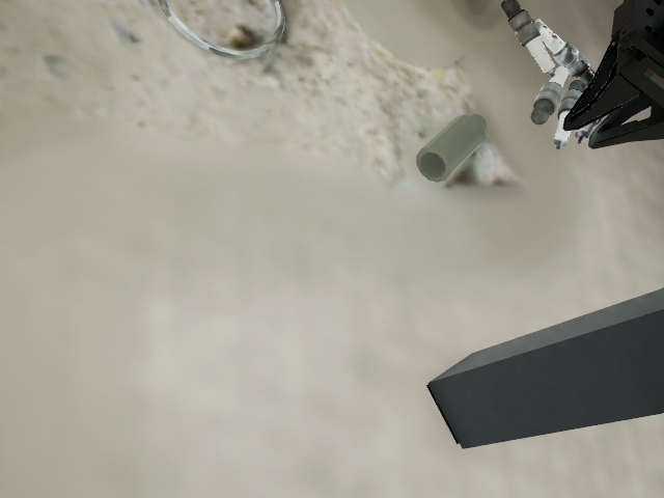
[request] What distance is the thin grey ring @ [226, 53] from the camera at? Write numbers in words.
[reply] four hundred eight millimetres
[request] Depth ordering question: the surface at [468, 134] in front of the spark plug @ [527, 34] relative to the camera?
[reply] yes
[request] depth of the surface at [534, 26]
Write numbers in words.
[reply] five hundred sixty-three millimetres
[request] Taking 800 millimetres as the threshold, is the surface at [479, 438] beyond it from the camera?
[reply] no
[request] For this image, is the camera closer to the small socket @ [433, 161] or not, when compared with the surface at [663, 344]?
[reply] no
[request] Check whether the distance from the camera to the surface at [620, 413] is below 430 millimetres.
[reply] yes
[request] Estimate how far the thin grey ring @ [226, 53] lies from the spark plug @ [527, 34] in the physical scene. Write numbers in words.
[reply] two hundred seventy-five millimetres
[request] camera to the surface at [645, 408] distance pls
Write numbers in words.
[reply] two hundred ninety-eight millimetres
